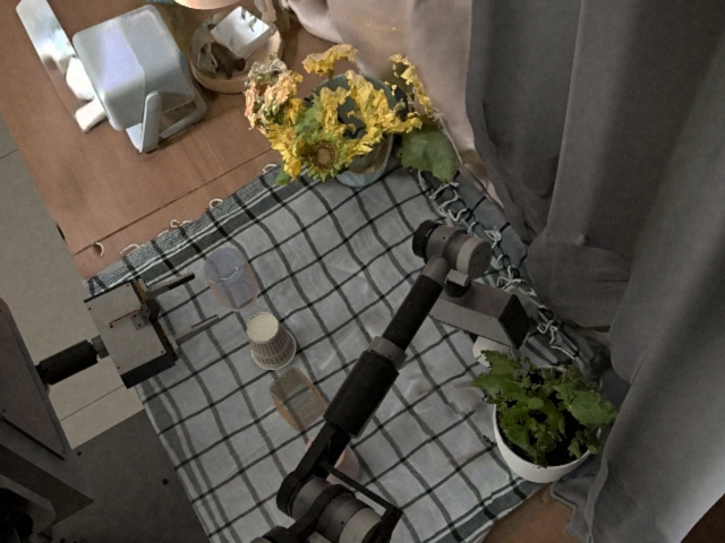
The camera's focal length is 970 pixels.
Report the point-to-point distance between the white rounded box at 135,57 and the clear square cup at 297,390. Answer in a sentence.
Answer: My estimate is 63 cm.
Which is farther away in this picture, the brown checked paper cup at 275,339 or the white plant pot at 531,420? Answer in a sentence.
Answer: The brown checked paper cup is the more distant one.
What is the distance between the white plant pot at 531,420 and the brown checked paper cup at 275,339, measured point to point? Tell me briefly.
Answer: About 42 cm.
The spot at pixel 417,201 — depth? Tell me briefly.
Answer: Maybe 167 cm.
